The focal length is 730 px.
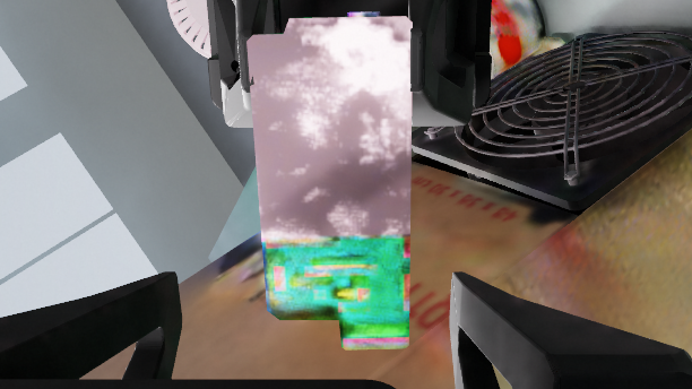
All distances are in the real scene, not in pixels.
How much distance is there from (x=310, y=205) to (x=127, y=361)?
0.768 ft

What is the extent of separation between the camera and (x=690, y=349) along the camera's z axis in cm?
35.9

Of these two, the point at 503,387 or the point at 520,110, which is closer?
the point at 503,387

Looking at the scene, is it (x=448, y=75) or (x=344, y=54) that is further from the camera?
(x=448, y=75)

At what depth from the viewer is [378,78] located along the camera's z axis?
0.586 ft

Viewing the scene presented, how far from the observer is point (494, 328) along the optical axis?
11.9cm

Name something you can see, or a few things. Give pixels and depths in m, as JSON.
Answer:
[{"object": "black fan", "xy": [553, 127], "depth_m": 0.362}, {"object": "circuit board", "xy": [304, 80], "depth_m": 0.179}]

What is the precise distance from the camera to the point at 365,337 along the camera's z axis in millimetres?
206

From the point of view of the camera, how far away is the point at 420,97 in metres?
0.189

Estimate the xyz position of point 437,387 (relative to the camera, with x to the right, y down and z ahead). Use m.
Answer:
(0.037, 0.079, 0.297)

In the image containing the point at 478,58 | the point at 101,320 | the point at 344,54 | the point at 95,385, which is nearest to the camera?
the point at 95,385

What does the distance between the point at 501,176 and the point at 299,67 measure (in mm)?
202

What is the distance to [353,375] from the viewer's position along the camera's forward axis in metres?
0.289

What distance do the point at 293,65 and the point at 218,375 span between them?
0.197 m

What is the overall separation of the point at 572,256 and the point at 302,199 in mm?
167

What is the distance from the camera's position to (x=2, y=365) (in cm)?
9.3

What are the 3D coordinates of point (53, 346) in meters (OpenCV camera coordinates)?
(-0.042, 0.022, 0.107)

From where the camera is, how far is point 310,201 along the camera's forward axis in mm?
190
